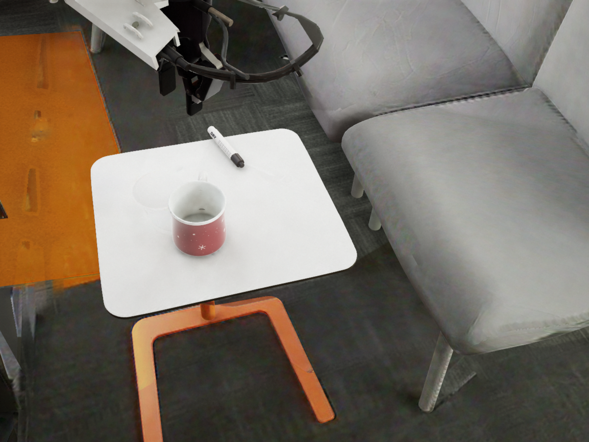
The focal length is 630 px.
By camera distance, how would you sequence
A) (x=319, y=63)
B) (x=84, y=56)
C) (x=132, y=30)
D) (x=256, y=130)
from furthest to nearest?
(x=84, y=56), (x=256, y=130), (x=319, y=63), (x=132, y=30)

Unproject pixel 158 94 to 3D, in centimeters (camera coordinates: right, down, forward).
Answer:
(-48.9, -45.6, 228.6)

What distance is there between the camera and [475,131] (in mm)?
1600

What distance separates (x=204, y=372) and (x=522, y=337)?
2.531 feet

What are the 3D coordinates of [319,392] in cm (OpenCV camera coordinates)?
(6.1, 42.8, 157.9)

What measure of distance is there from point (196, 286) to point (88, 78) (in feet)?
5.137

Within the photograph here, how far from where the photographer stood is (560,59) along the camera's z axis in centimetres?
164.7

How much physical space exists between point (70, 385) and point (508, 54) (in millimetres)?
1507

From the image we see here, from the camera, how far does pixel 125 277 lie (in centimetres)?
101.1

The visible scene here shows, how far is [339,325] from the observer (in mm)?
1720

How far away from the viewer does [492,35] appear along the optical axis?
1.916 metres

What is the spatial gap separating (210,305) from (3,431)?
546 mm

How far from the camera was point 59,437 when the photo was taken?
147.5 centimetres

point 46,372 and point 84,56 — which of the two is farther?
point 84,56

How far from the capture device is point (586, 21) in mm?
1536

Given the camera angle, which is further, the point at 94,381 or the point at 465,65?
the point at 465,65

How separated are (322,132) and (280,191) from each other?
3.602ft

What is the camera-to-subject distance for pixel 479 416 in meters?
1.579

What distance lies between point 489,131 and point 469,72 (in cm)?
25.6

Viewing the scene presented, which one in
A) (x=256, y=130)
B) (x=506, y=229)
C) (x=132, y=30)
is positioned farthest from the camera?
(x=256, y=130)

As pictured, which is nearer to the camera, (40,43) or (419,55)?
(419,55)

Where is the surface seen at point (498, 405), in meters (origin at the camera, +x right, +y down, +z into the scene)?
(0.515, 0.467, 1.601)

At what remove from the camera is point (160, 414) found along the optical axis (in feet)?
5.007
